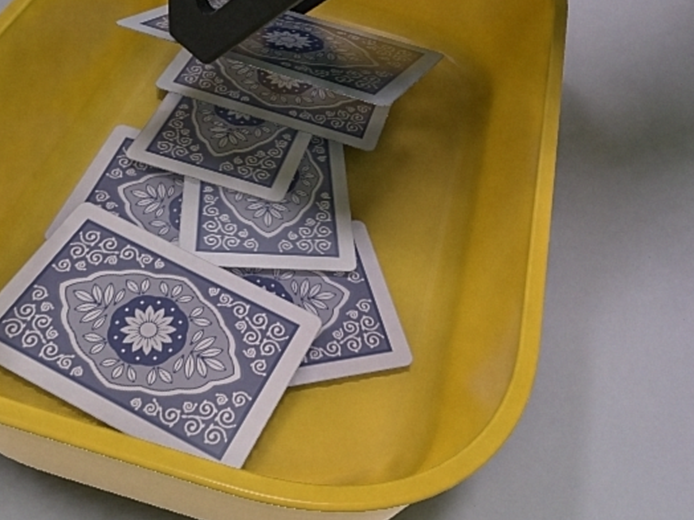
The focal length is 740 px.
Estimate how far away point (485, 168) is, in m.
0.269
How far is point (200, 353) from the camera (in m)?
0.212
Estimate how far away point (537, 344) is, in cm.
17.0
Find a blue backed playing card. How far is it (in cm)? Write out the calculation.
Position in the image: (240, 240)
Edge pixels: (181, 203), (349, 203)
Apparent size = 349 - 181 = 168 px
Actual size ~ 5.8 cm
Distance from the camera = focal length * actual size / apparent size = 740 * 5.8 / 168 = 25.5 cm
